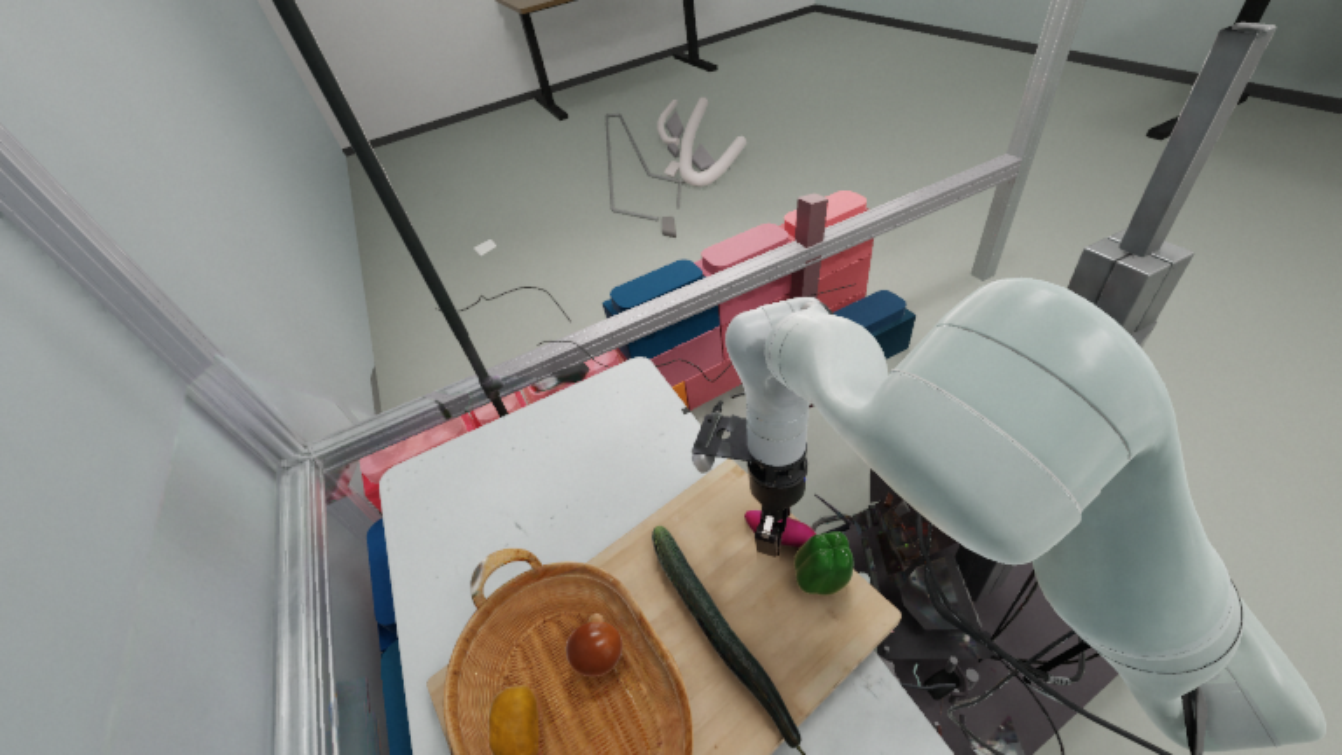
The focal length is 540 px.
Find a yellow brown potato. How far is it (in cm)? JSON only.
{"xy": [521, 727], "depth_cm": 64.4}
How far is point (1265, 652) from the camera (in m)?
0.398
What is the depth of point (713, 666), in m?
0.714
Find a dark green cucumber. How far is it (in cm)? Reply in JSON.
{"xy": [778, 713], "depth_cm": 64.3}
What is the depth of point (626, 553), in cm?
84.7
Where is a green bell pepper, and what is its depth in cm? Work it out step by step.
Pixel: (830, 553)
Edge pixels: (818, 534), (828, 593)
Size in the image = √((828 − 818)² + (593 − 534)²) = 60 px
Actual size ≈ 8.4 cm
Distance from the camera = focal length × actual size ÷ size in the image = 540 × 8.4 ÷ 60 = 75.6 cm
